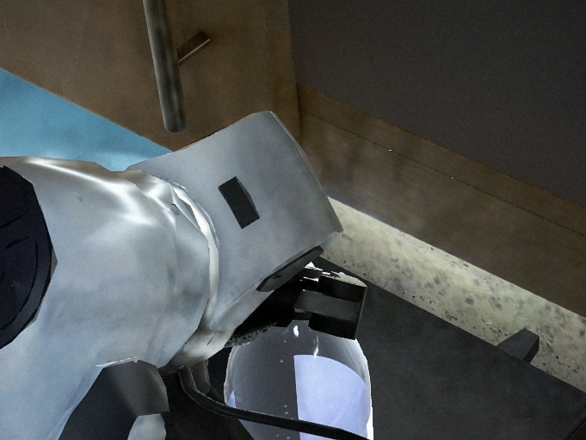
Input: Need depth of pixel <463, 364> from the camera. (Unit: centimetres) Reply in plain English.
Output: Pixel <463, 364> sits 127.1 cm from the camera.
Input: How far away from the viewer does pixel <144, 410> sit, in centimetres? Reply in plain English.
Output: The depth at pixel <144, 410> is 68.4 cm.
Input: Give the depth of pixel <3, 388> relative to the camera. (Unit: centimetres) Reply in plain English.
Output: Relative to the camera, pixel <3, 388> sits at a depth of 63.8 cm.
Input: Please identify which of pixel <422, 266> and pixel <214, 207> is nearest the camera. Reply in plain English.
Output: Between pixel <422, 266> and pixel <214, 207>, the one that comes first in depth is pixel <214, 207>.
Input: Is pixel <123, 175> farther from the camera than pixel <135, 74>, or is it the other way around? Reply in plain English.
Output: Of pixel <123, 175> and pixel <135, 74>, the one with the larger depth is pixel <135, 74>.
